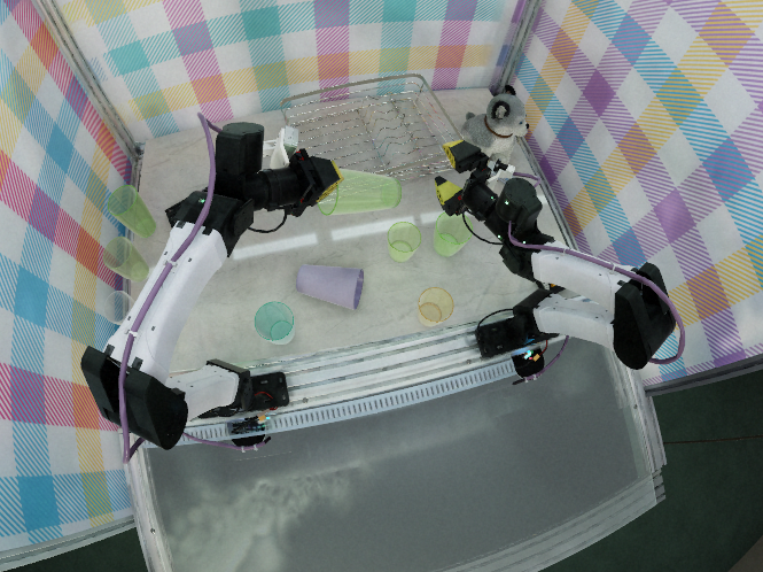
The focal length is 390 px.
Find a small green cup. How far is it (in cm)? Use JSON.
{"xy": [402, 237], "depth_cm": 88.3}
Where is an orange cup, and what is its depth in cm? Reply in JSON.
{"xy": [437, 302], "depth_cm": 82.7}
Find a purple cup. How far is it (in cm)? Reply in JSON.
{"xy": [340, 281], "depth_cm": 77.4}
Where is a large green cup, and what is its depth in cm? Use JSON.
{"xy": [356, 199], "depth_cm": 64.3}
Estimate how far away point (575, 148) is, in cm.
90.5
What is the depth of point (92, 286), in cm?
73.6
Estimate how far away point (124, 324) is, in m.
0.346
